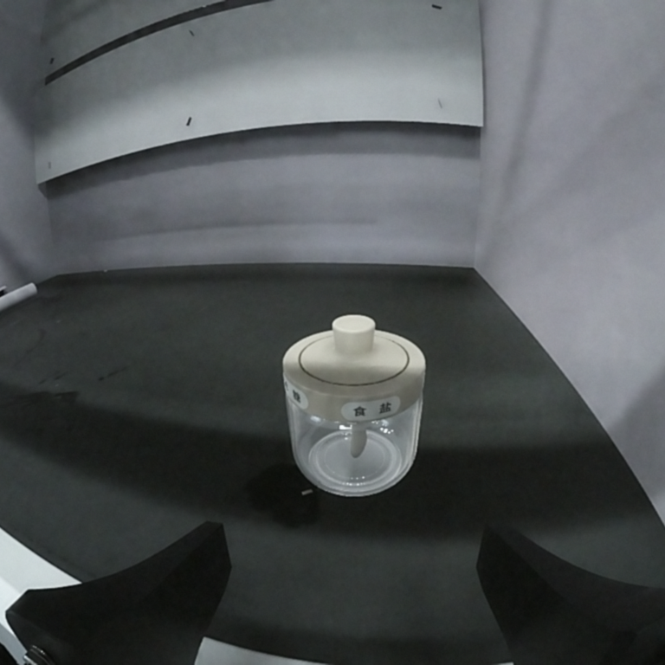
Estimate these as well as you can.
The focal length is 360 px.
L/R of the jar at pixel column 331, row 421 w.r.t. gripper = left
gripper-frame up/down to the jar at pixel column 331, row 421 (inches; positive means up) = +0.9
the jar at pixel column 331, row 421 forward distance from tips along the gripper's pointing direction (inches) = 2.9
left-right and up-down from the gripper's centerline to the spot at pixel column 437, row 615 (inches; count right and up as positive) = [+1.5, -2.5]
